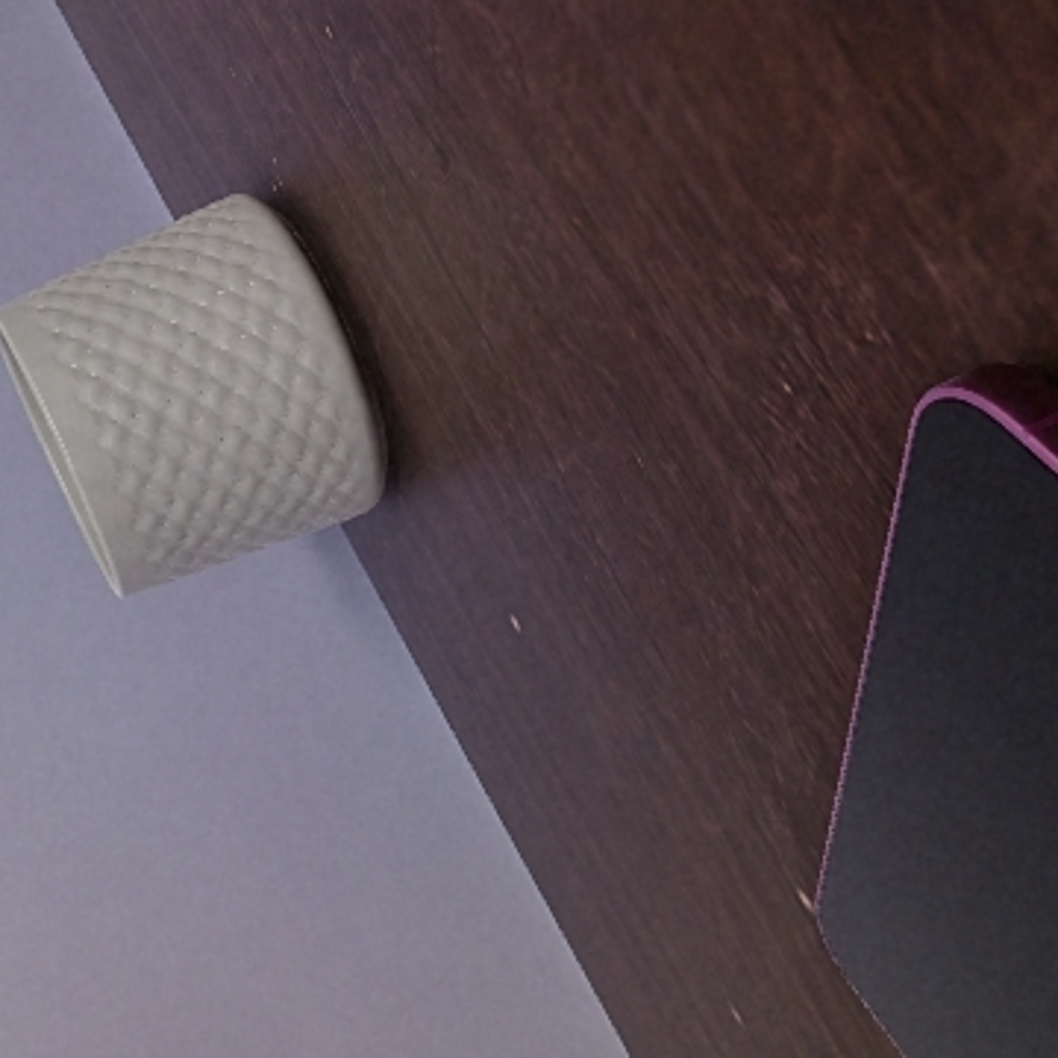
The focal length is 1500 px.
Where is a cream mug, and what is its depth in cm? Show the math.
Pixel: (183, 357)
Endpoints: (131, 244), (269, 546)
Apparent size = sqrt((269 - 131)^2 + (546 - 244)^2) = 332 px
Actual size ≈ 9.3 cm
Distance from the camera = focal length * actual size / apparent size = 1500 * 9.3 / 332 = 42.0 cm
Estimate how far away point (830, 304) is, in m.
0.198
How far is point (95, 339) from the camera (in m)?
0.398
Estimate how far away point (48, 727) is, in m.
0.548
